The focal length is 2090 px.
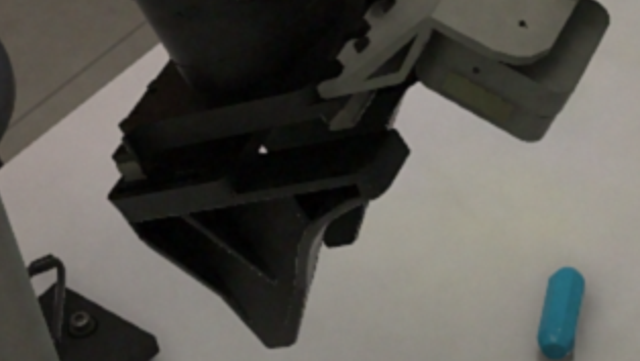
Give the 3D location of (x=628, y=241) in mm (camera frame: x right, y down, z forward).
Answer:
(152, 30, 1039)

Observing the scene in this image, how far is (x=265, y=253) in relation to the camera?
26.23 inches

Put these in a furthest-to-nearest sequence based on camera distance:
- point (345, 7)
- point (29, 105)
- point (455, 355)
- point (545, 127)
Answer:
point (29, 105) → point (455, 355) → point (345, 7) → point (545, 127)

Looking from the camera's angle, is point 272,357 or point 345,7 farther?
point 272,357

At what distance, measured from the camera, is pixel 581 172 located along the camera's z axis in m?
1.08

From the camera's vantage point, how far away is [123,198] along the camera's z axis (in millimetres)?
646

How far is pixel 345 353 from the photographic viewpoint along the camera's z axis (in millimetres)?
1012

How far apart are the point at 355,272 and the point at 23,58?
1.54 meters

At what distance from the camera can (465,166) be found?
110.2 centimetres

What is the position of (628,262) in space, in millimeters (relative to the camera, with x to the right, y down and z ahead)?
(150, 40, 1028)

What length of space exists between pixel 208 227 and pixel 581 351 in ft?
1.24

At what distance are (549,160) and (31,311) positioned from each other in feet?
2.68

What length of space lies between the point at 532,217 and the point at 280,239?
423 millimetres

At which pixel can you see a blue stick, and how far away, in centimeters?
(563,282), 100.0 centimeters

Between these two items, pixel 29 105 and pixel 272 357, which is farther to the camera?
pixel 29 105

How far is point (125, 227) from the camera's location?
3.647 feet

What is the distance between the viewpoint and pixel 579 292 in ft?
3.28

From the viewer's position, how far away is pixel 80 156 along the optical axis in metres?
1.17
